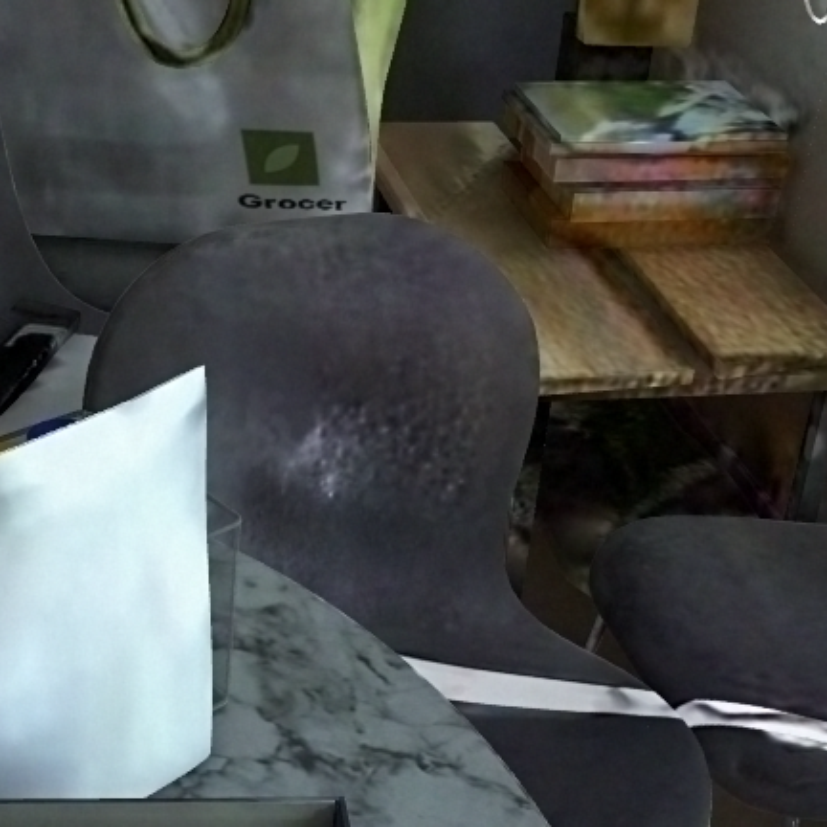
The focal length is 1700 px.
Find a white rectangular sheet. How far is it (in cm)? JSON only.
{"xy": [108, 619], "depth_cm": 81.4}
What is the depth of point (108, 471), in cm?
77.5
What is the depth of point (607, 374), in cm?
201.8
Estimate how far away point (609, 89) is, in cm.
244.1
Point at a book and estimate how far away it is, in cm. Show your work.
Location: (621, 113)
Opposite edges: (534, 111), (761, 111)
Span in the image = 761 - 534 = 227 px
Actual span ~ 33.4 cm
Distance = focal length * actual span / span in the image = 1700 * 33.4 / 227 = 250.1 cm
